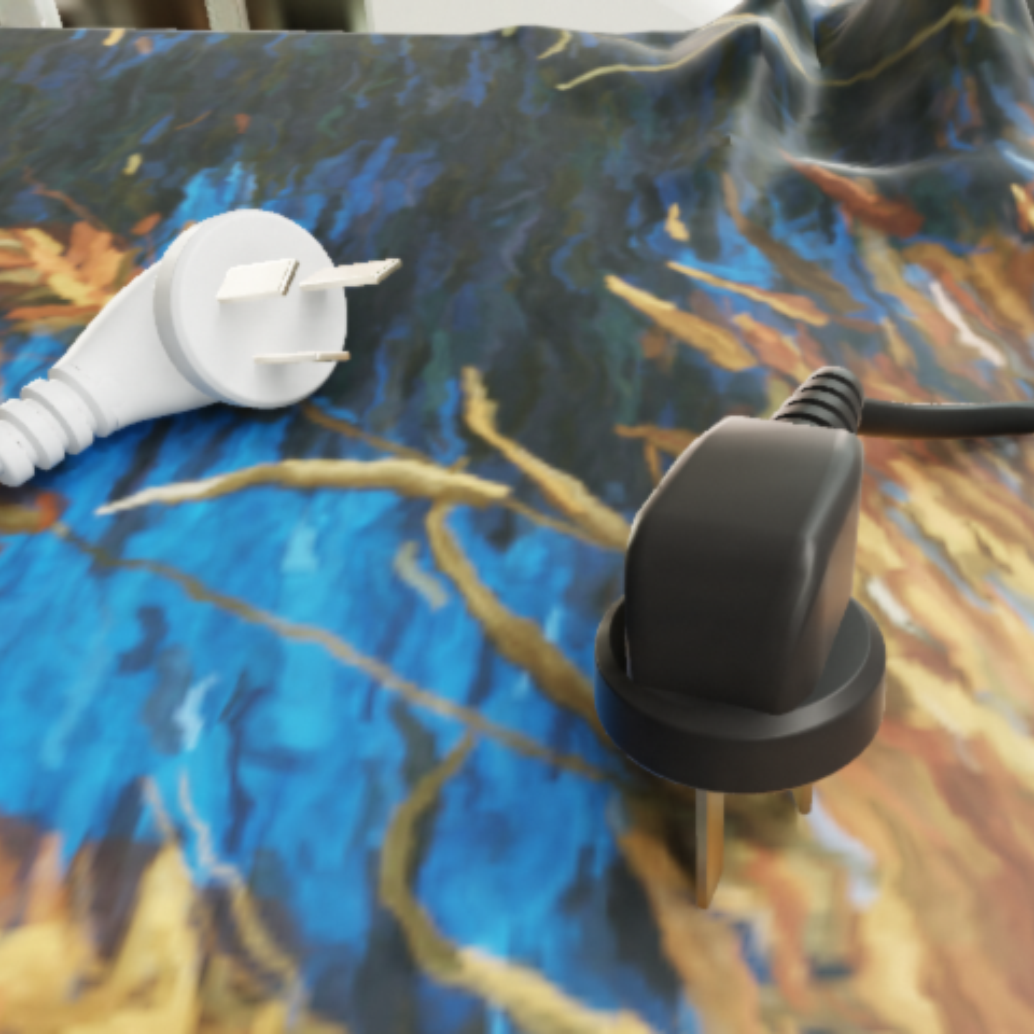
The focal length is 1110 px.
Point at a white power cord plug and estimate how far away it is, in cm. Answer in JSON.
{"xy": [270, 345], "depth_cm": 18.5}
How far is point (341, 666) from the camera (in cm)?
15.1
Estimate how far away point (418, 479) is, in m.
0.179
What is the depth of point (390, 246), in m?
0.235
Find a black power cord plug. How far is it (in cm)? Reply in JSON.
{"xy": [722, 580], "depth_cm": 10.7}
